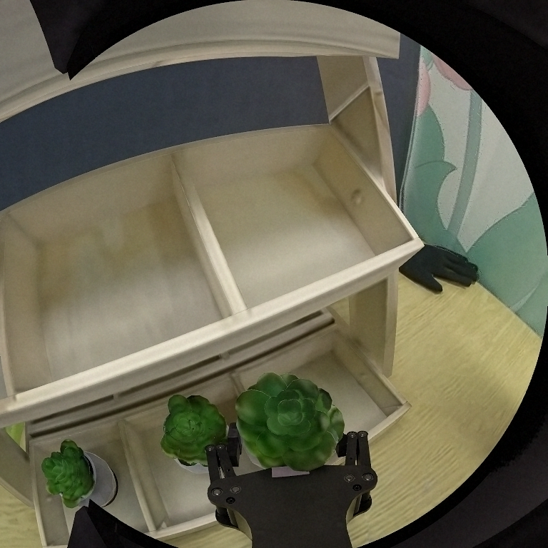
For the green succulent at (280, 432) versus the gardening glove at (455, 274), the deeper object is the gardening glove.
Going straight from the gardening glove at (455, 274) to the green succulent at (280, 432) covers 44.7 centimetres.
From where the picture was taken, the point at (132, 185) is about 16.9 centimetres away.
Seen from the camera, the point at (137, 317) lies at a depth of 15.6 centimetres.
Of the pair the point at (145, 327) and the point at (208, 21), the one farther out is the point at (145, 327).
